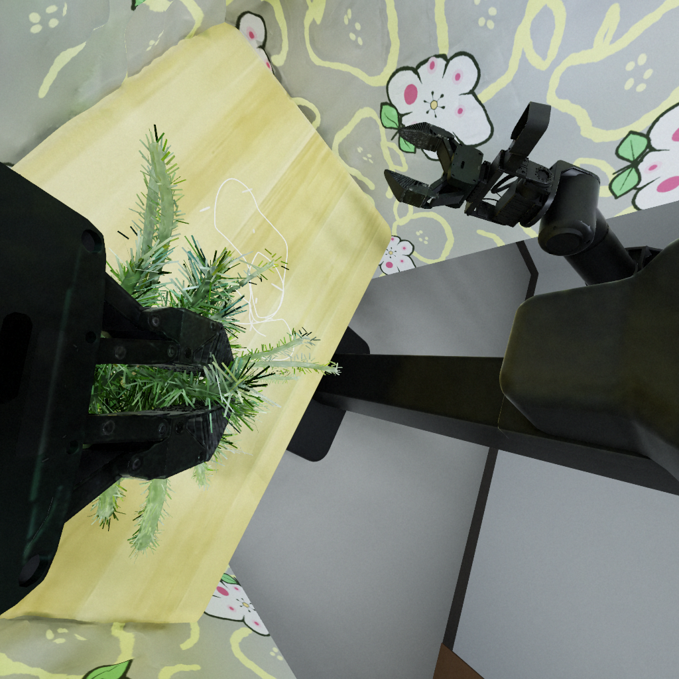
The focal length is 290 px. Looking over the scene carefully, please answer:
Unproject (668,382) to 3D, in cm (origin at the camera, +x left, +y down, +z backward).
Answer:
(-29.0, 3.8, -25.7)

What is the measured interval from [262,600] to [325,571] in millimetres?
370

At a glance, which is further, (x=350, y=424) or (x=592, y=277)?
(x=350, y=424)

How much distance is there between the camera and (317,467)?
61.82 inches

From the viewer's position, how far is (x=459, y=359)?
665 millimetres

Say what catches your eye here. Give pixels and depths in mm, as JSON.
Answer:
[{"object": "small green artificial tree", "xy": [157, 157], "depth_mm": 135}]

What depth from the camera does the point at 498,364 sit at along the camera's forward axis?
1.952ft

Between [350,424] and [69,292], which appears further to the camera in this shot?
[350,424]

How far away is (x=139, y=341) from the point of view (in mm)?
101

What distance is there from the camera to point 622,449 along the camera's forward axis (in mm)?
367

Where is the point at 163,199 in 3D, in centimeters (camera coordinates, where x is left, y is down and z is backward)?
(9.2, -7.3, -15.2)

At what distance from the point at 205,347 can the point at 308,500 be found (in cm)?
161.7

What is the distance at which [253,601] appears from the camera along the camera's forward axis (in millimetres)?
1335

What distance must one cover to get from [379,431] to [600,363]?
1661mm

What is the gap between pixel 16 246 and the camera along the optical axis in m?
0.05

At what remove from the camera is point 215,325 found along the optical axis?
153 millimetres

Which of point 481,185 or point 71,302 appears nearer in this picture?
point 71,302

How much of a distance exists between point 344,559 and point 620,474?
5.378ft
